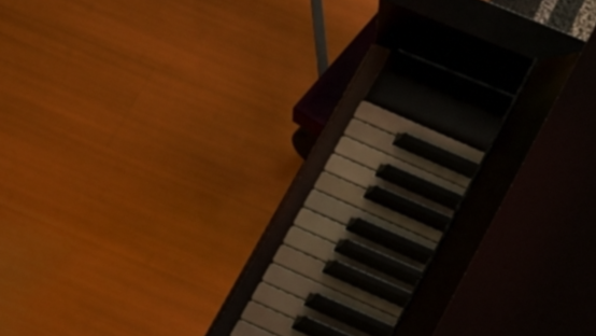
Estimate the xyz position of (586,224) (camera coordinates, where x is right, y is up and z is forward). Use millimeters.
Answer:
(219, -43, 2319)

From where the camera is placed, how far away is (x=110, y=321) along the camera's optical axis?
3.76m

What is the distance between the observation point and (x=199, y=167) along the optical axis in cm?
388.8

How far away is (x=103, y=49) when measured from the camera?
13.065 ft

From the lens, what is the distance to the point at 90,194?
386.0 cm

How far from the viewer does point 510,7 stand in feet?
13.24

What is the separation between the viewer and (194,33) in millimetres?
4000

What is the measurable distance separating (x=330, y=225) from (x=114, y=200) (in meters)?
0.93

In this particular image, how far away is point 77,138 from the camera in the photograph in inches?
153.75

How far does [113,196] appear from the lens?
386.0 cm

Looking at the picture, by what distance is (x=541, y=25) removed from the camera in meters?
3.03

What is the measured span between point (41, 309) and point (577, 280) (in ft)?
5.14

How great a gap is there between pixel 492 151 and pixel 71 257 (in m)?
0.99

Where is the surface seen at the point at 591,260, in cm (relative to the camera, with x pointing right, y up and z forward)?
(22.0, -6.9, 230.2)

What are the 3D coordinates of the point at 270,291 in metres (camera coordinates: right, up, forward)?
(-0.026, -0.117, 2.924)

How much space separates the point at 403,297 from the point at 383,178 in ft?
0.47
